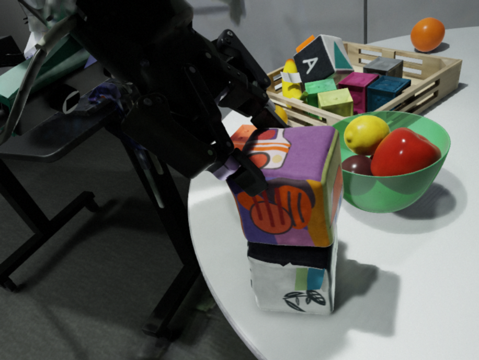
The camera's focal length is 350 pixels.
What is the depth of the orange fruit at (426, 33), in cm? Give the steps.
True span ≈ 7.0 cm
Edge pixels: (416, 23), (438, 45)
Span in pixels = √((438 - 416)² + (45 - 23)²) = 31 px
Depth = focal length · true span / span in pixels = 350 · 7.0 / 31 = 79.0 cm
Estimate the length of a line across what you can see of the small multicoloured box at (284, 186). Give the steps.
True span ≈ 9.7 cm
Edge pixels: (282, 128), (287, 245)
Span in pixels = √((287 - 282)² + (245 - 128)²) = 117 px
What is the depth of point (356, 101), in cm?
64.0
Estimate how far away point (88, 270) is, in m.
1.554
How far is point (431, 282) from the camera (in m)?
0.367
